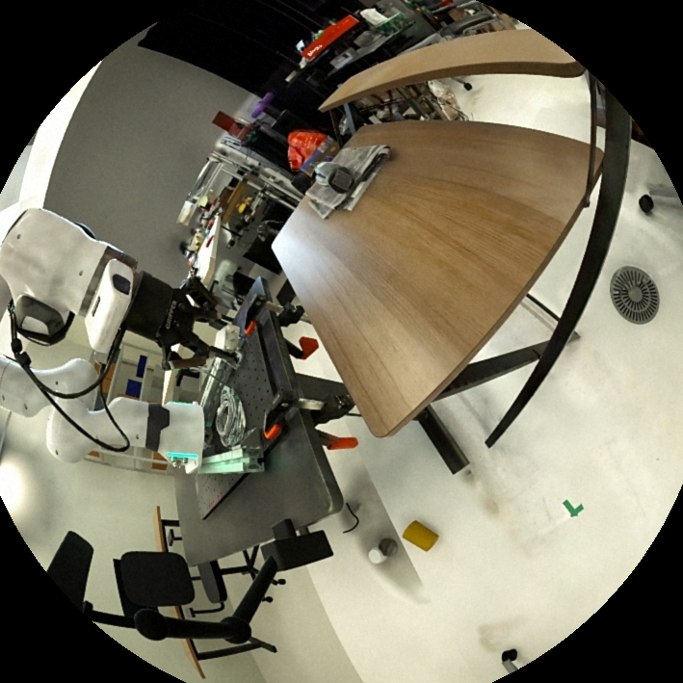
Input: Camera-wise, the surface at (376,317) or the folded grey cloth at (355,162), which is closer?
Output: The surface at (376,317).
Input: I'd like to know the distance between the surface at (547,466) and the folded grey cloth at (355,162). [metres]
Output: 1.002 metres.
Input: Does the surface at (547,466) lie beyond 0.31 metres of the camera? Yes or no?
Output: Yes.
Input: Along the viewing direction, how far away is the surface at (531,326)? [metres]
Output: 0.731 metres.
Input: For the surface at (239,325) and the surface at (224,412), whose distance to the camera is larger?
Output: The surface at (239,325).
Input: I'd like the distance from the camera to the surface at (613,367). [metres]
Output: 0.473 metres.
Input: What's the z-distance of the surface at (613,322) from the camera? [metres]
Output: 0.495 metres.
